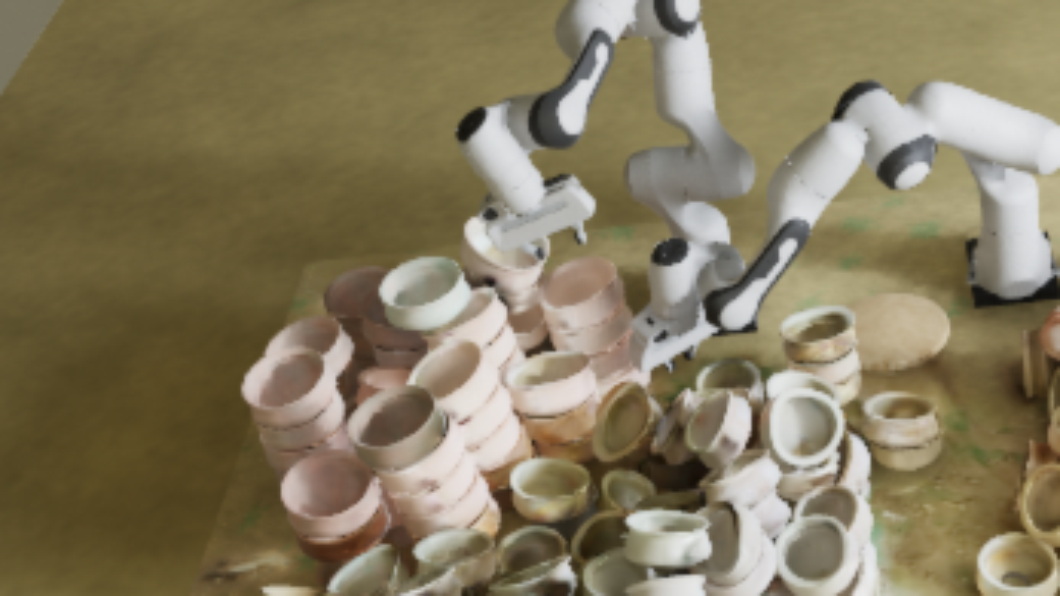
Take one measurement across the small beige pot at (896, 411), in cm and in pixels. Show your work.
True span ~ 12.2 cm
Edges: (865, 420), (933, 420)
Apparent span = 933 - 865 = 68 px
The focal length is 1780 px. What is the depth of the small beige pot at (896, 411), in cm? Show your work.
Distance = focal length * true span / apparent span = 1780 * 12.2 / 68 = 319.4 cm
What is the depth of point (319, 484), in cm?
308.3
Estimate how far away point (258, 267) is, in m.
4.088
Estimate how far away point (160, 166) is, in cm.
452.4
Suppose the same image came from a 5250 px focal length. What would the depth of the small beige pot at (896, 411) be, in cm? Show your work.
Distance = focal length * true span / apparent span = 5250 * 12.2 / 68 = 941.9 cm
